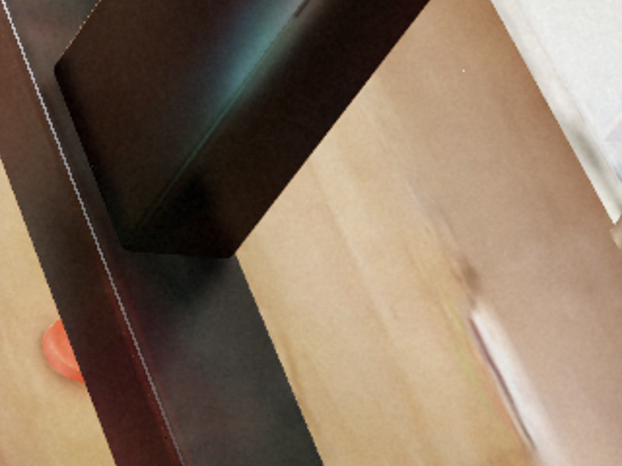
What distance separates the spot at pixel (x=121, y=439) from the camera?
1.31 meters.

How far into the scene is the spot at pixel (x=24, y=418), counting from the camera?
1.45 meters.

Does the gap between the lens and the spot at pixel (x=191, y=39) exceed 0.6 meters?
Yes.

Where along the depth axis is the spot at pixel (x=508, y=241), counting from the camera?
1.72 meters.

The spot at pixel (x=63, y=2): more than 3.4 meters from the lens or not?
No.

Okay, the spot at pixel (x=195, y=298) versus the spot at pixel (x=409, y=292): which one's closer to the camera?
The spot at pixel (x=195, y=298).

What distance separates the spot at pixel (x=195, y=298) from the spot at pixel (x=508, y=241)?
0.41 meters.

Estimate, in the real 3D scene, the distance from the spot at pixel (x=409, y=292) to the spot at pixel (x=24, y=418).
0.27 meters.

